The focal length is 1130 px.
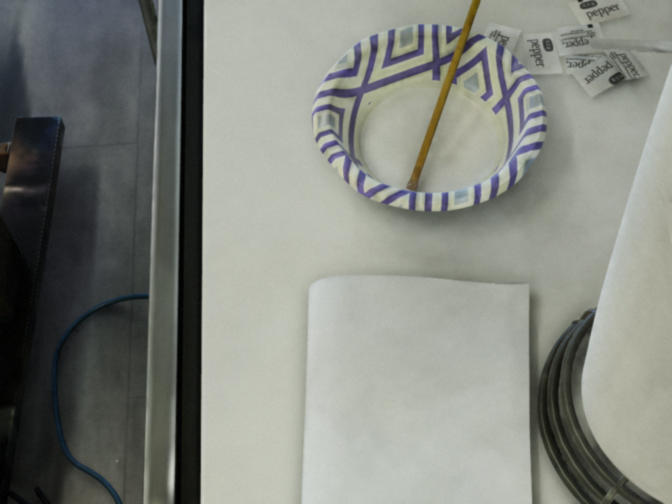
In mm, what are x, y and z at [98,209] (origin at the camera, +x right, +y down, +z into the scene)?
(-379, -67, 1806)

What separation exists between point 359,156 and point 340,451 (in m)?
0.214

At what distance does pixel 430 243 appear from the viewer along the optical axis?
72.6cm

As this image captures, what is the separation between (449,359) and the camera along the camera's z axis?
0.666 metres

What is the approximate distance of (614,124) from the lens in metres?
0.769

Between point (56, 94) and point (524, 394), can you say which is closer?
point (524, 394)

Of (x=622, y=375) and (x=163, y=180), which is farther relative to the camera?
(x=163, y=180)

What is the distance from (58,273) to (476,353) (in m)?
1.193

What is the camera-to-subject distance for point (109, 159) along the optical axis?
185.7 centimetres

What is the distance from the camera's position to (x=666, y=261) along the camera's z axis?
44.5 cm

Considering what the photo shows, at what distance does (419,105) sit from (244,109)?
0.399ft

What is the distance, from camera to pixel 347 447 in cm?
63.7

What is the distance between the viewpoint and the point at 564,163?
75.4cm

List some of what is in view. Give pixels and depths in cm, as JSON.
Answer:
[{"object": "thin strip", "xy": [641, 46], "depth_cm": 66.6}, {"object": "black wire towel holder", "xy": [564, 360], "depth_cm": 64.4}, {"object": "thin amber-brown stick", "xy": [454, 65], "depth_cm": 75.8}, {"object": "pepper packet", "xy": [629, 65], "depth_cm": 78.9}]

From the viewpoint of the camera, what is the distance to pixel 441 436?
0.643 metres

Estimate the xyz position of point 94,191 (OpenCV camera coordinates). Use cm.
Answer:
(-38.9, -9.8, 182.5)

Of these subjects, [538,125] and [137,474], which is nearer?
[538,125]

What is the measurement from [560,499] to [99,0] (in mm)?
1630
